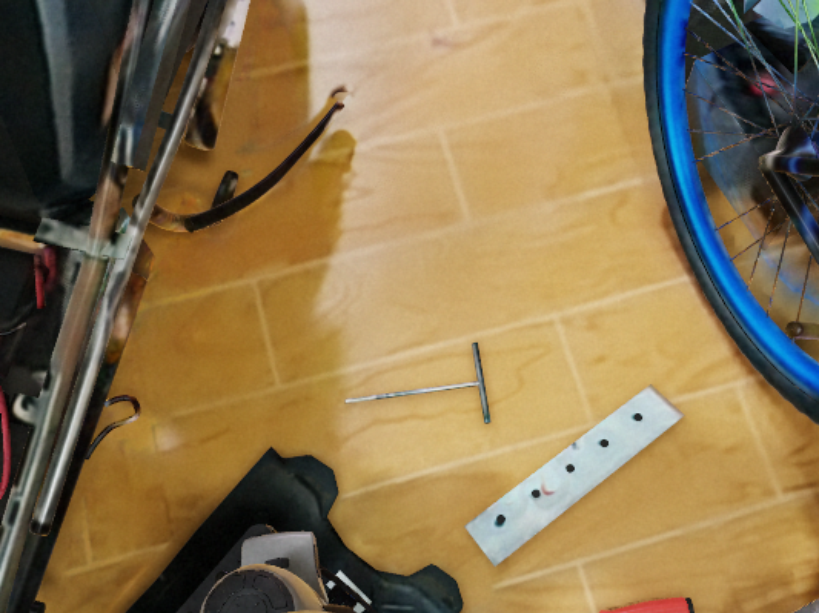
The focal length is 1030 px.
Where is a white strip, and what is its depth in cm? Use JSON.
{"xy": [540, 510], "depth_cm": 119.8}
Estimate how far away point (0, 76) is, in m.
0.829
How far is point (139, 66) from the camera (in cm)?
90.6
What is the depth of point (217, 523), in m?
1.175
